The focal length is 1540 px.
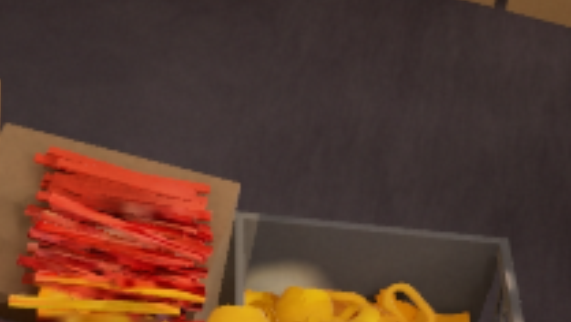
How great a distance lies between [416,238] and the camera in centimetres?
224.1

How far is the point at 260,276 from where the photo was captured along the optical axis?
2285 mm

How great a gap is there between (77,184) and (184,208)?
0.467 ft

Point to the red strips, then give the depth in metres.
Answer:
[129,236], 1.927 metres

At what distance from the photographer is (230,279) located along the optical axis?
7.124ft

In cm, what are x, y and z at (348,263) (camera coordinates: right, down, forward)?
(9.3, 15.1, 227.1)

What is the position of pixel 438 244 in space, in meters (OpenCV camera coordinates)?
(0.223, 0.122, 2.249)

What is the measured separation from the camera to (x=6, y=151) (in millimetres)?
2054

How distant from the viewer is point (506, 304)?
2.179m

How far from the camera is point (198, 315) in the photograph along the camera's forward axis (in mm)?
1926

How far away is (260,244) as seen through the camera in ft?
7.349

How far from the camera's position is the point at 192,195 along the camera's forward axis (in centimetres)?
200.4
